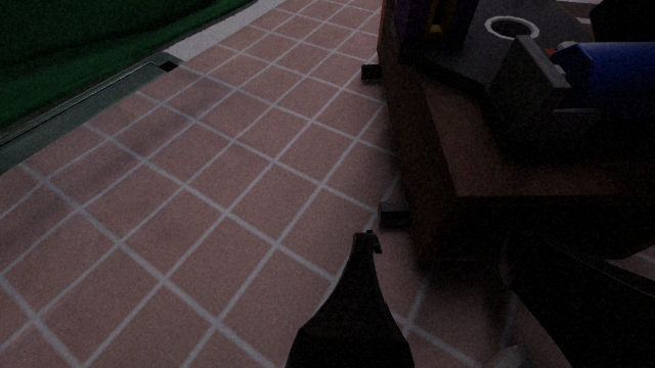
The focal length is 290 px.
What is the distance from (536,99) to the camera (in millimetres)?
93

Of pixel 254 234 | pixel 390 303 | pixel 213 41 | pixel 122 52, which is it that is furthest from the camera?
pixel 213 41

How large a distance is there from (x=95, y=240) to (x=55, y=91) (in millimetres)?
156

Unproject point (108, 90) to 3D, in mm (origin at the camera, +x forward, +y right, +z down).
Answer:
(251, -191, -82)

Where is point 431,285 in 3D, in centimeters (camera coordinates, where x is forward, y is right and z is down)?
(14.8, 5.4, 5.2)

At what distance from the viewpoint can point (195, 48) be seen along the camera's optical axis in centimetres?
29.3

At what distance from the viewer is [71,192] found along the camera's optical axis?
18.6 cm

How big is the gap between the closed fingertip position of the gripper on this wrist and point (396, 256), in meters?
0.04

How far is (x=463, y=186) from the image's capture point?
0.10 metres

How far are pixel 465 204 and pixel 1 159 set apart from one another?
0.990ft

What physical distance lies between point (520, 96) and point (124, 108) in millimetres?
273

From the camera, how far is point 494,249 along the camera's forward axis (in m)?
0.14

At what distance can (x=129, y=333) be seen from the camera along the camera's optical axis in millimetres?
138

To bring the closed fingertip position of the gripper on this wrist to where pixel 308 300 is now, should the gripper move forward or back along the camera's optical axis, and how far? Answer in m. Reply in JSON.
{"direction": "forward", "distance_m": 0.026}

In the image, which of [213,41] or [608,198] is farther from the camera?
[213,41]

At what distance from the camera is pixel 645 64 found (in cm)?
8.9

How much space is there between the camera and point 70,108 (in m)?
0.24

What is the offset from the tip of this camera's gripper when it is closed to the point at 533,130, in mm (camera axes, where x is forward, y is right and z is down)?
(-21, 25, -44)

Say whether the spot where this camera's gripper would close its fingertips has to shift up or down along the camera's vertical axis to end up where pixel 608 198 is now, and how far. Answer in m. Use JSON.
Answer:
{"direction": "up", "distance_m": 0.020}

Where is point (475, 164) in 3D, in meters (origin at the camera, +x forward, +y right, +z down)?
(0.107, 0.055, -0.007)

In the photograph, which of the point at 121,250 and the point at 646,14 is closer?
the point at 646,14

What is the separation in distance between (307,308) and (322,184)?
0.08 m

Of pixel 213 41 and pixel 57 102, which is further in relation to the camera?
pixel 213 41

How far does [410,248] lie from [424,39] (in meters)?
0.11

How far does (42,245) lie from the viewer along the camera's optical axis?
0.17 m

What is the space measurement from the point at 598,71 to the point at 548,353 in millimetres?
120

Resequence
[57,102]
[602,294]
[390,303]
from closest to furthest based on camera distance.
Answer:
[602,294] → [390,303] → [57,102]
